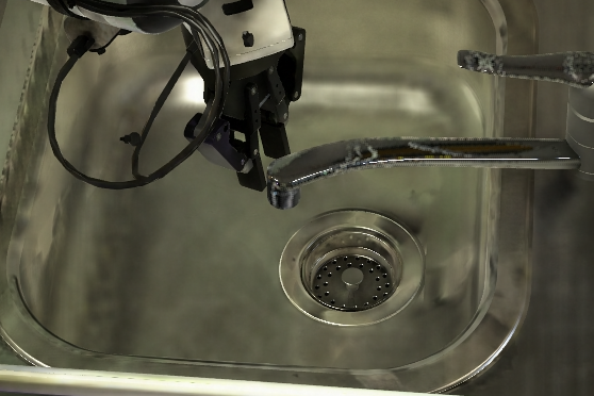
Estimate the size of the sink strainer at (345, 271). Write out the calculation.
Real span ~ 8.1 cm
Edges: (301, 271), (401, 271)
Span in pixels = 401 - 301 = 100 px
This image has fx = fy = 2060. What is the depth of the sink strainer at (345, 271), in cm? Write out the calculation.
Distance = focal length * real span / span in pixels = 2060 * 8.1 / 100 = 166.9 cm
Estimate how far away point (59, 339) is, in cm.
145.3
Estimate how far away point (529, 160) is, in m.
1.472
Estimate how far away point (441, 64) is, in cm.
174.3
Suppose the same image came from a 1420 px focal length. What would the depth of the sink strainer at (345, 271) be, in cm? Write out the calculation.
Distance = focal length * real span / span in pixels = 1420 * 8.1 / 100 = 115.0 cm
